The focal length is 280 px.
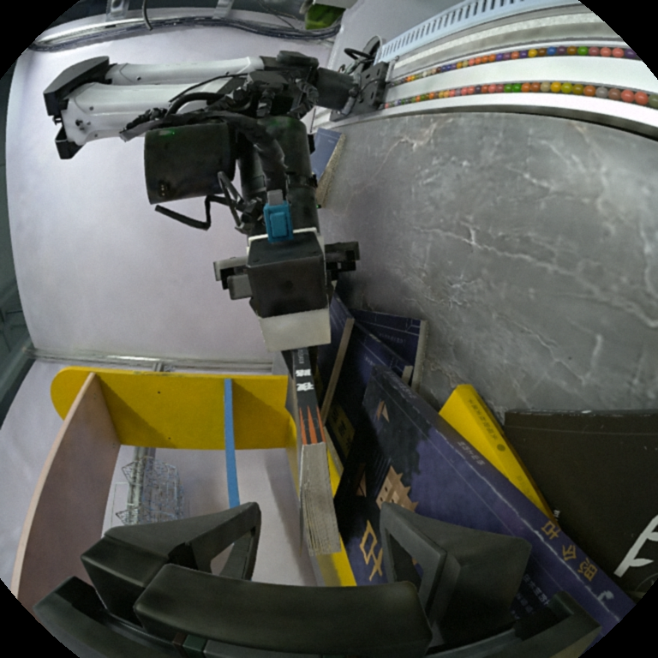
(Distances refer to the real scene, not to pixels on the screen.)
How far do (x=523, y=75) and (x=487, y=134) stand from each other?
53 mm

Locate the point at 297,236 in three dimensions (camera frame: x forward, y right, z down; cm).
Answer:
(12.2, -1.4, -4.2)

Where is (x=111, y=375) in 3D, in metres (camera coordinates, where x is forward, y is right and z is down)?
(0.402, -0.390, 0.084)

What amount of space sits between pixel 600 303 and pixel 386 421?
0.134 meters

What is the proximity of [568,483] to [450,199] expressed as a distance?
18.5 cm

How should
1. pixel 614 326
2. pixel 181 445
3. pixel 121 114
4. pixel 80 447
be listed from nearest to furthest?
pixel 614 326, pixel 121 114, pixel 80 447, pixel 181 445

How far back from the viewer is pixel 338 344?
266 mm

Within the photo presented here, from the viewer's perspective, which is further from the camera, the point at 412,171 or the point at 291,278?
the point at 412,171

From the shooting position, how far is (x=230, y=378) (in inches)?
18.88

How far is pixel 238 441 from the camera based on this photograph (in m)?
0.556

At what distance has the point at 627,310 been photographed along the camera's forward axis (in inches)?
2.70

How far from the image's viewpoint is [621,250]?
0.069 metres

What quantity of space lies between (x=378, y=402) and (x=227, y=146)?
0.649 feet

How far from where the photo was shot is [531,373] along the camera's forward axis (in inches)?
4.58

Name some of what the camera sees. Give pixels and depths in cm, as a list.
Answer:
- white wire rack basket [176, 472]: 46.7 cm
- yellow book [486, 432]: 10.7 cm
- dark blue book [410, 335]: 20.7 cm
- black book [314, 457]: 12.9 cm

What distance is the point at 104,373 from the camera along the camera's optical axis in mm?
396

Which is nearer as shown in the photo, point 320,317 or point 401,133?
point 320,317

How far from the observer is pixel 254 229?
0.611ft
